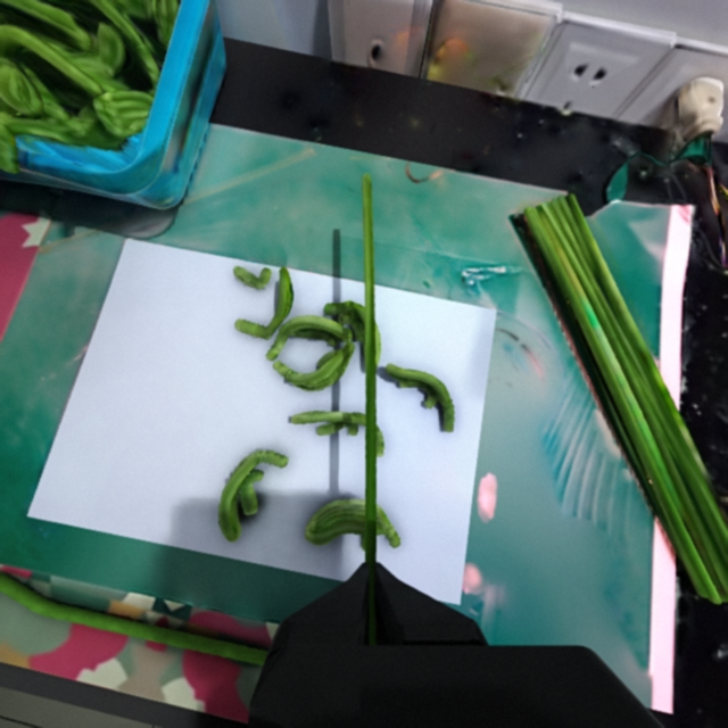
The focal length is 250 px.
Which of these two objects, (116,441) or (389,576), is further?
(116,441)

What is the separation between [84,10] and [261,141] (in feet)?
0.344

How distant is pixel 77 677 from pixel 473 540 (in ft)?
0.892

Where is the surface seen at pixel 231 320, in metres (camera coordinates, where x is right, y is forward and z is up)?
(-0.102, 0.195, 0.034)

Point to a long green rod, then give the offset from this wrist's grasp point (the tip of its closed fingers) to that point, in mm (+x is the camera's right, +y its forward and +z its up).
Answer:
(71, 613), offset (-191, 40, -57)

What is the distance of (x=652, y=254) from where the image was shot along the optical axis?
0.684 ft

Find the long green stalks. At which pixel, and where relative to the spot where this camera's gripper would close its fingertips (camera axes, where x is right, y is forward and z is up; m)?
(679, 479), offset (0.212, 0.051, 0.024)

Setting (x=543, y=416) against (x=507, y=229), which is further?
(x=507, y=229)

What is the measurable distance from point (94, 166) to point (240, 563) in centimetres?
27.1

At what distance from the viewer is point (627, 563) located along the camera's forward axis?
17.6 centimetres

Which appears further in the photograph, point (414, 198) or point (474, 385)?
point (414, 198)

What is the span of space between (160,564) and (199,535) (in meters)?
0.031

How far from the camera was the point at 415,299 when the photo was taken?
19.9 centimetres

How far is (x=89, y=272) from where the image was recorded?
199 millimetres

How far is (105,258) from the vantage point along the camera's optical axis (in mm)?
201

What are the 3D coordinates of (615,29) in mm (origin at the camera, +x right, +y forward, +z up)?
(185, 186, 246)

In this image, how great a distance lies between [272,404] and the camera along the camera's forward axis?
0.187 metres

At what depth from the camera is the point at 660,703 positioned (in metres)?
0.165

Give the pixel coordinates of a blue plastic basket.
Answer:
(157, 180)

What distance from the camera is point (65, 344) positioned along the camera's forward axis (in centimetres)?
19.1
